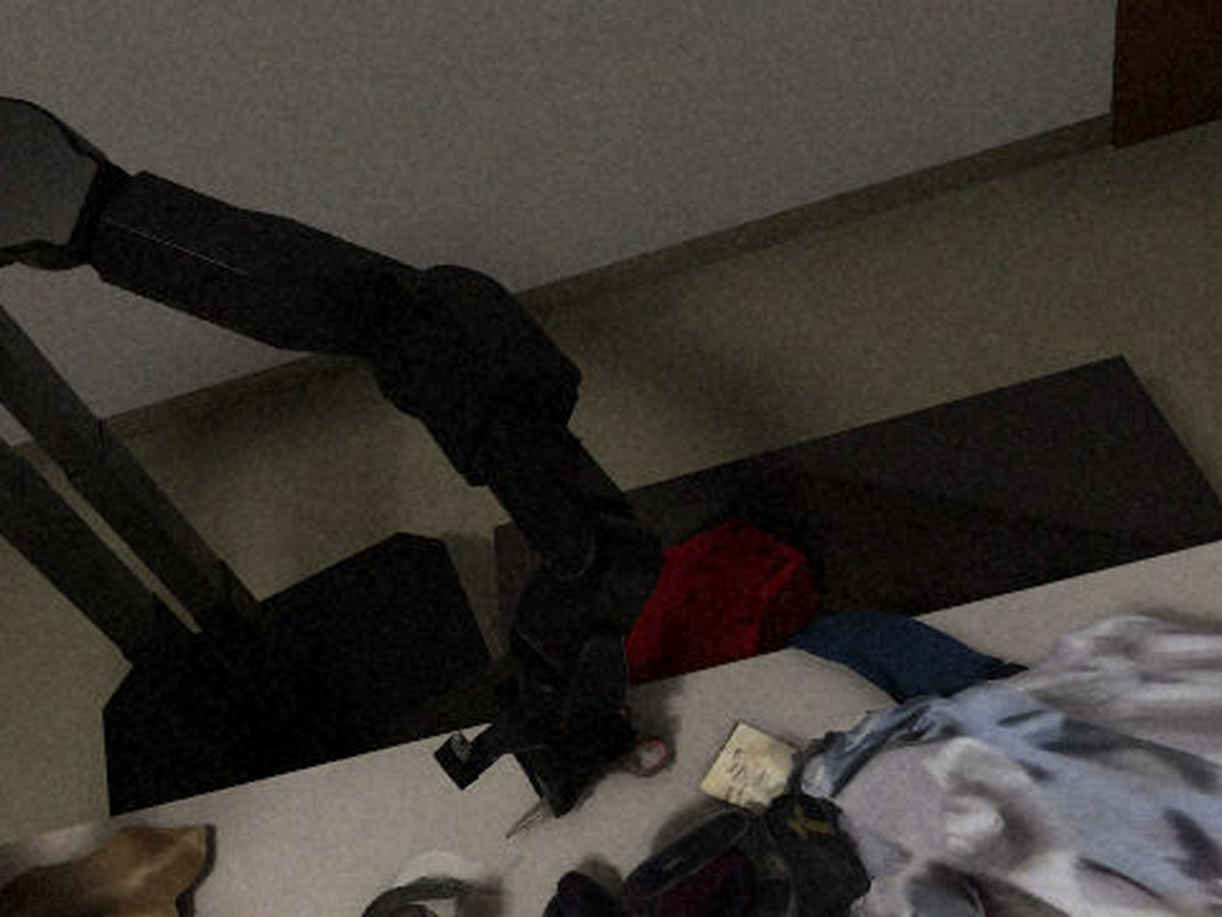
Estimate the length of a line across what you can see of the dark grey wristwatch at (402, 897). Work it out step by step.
Real size ≈ 6.9 cm
Endpoints: (366, 907), (453, 885)
Size in pixels = √((453 − 366)² + (907 − 885)²) = 90 px
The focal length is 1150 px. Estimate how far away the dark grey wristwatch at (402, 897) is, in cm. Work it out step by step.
Distance from the camera = focal length × real size ÷ size in pixels = 1150 × 6.9 ÷ 90 = 88.2 cm
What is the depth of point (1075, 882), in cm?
63.1
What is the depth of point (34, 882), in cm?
96.5
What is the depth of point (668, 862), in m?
0.771
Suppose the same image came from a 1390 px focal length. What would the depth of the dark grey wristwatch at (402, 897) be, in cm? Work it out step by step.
Distance from the camera = focal length × real size ÷ size in pixels = 1390 × 6.9 ÷ 90 = 106.6 cm
